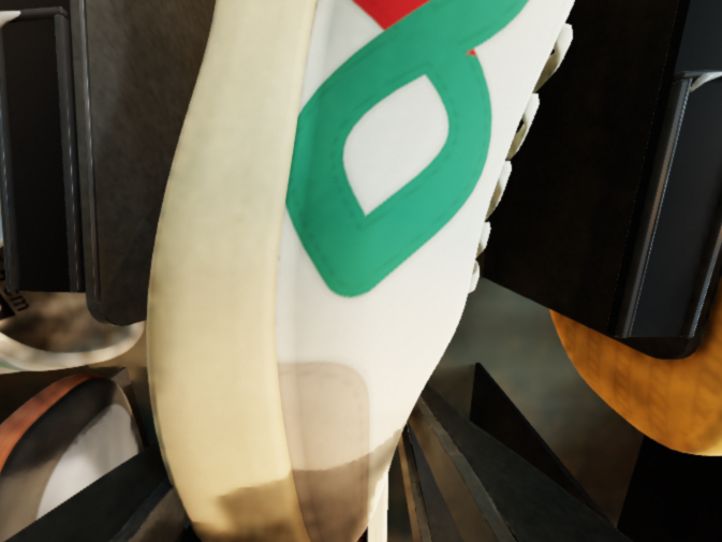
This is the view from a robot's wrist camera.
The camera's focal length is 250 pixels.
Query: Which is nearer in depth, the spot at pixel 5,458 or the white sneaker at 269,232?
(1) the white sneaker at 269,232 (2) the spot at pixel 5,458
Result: (1) the white sneaker at 269,232
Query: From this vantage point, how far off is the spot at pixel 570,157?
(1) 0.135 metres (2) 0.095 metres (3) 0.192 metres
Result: (1) 0.135 metres
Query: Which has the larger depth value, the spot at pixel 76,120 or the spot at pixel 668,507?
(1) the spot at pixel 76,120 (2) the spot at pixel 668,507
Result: (2) the spot at pixel 668,507
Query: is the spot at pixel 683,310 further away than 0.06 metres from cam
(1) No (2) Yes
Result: (2) Yes
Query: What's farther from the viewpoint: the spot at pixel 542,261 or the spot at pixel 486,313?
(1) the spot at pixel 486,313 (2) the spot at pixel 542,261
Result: (1) the spot at pixel 486,313
